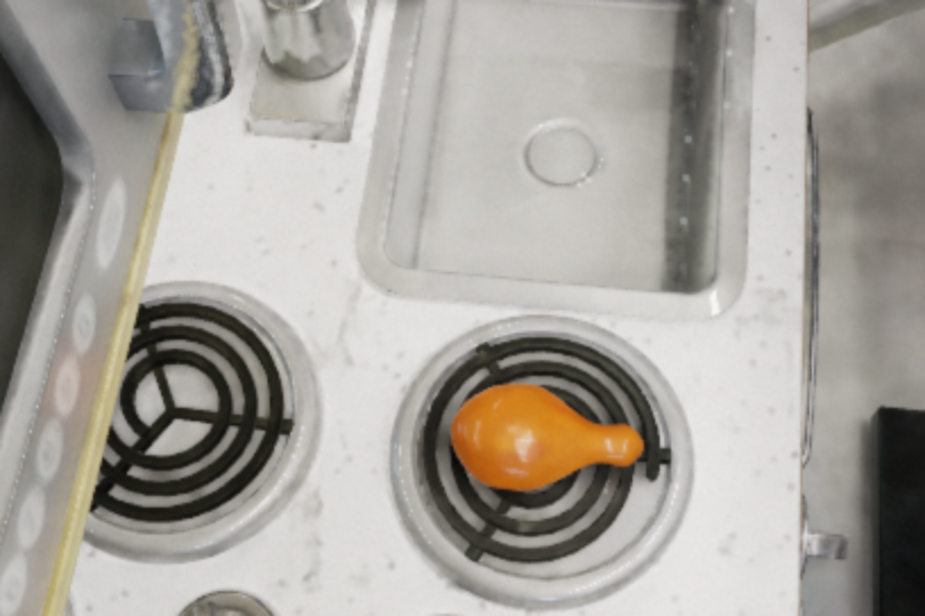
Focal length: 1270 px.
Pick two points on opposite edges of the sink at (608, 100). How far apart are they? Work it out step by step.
True span: about 18.6 cm
Edge pixels: (383, 80), (752, 113)
Span in the image = sqrt((752 - 383)^2 + (113 - 80)^2) = 370 px
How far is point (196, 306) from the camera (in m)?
0.588
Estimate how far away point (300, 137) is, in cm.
64.1
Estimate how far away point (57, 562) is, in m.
0.310
